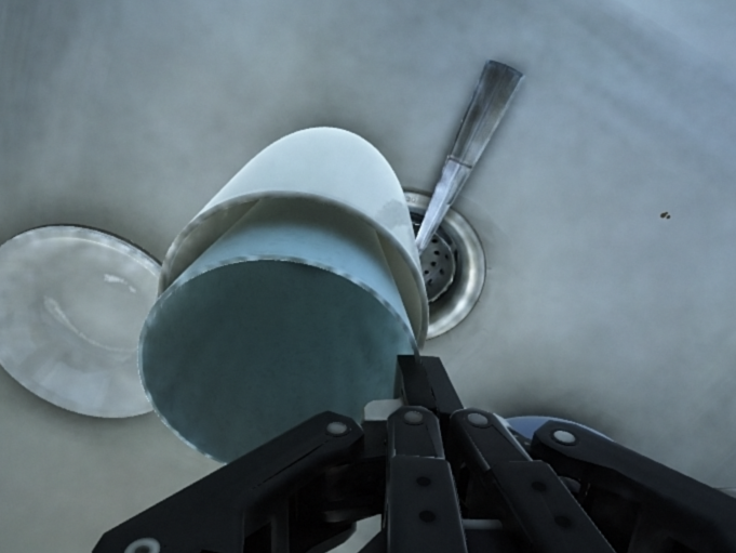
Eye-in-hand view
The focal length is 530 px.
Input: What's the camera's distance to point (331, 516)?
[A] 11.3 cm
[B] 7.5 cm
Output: A
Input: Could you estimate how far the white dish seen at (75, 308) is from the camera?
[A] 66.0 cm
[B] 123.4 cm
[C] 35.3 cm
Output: C
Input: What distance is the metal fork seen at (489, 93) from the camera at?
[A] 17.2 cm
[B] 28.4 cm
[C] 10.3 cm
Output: B
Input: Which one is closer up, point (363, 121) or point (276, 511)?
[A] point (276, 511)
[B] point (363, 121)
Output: A
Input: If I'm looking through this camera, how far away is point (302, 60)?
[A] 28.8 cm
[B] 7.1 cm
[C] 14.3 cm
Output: A
